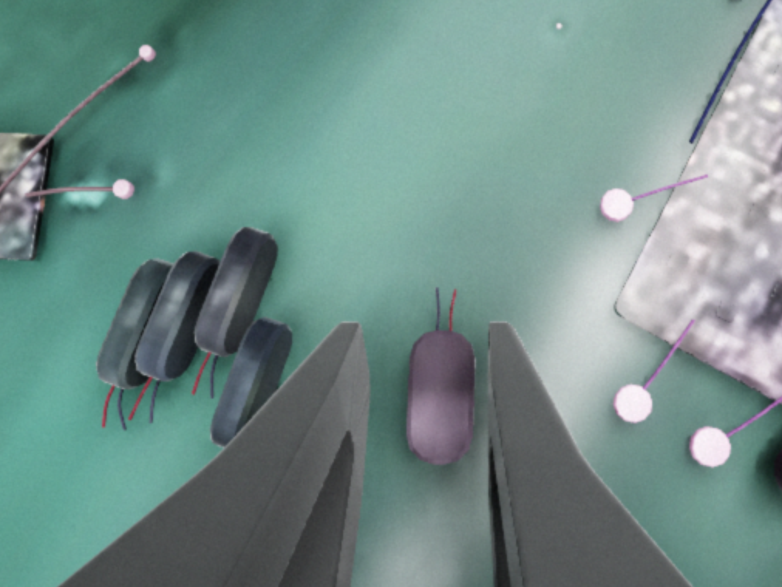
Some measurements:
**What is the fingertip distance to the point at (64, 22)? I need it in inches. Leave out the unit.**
3.7

